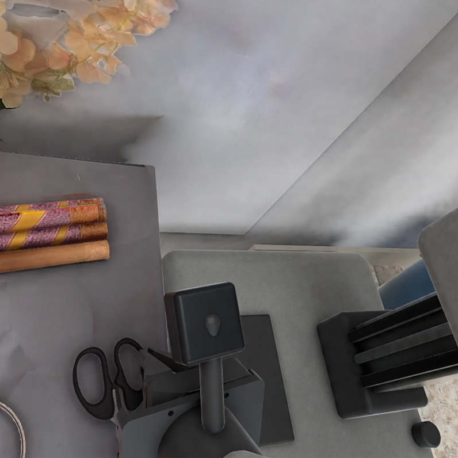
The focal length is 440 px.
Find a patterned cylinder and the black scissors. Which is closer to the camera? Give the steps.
Patterned cylinder: at (96, 214), depth ≈ 43.1 cm
Black scissors: at (109, 399), depth ≈ 34.9 cm
Comparison: 34.9 < 43.1
Answer: black scissors
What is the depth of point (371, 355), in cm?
68.3
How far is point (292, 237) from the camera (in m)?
0.999
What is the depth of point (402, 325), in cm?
64.9
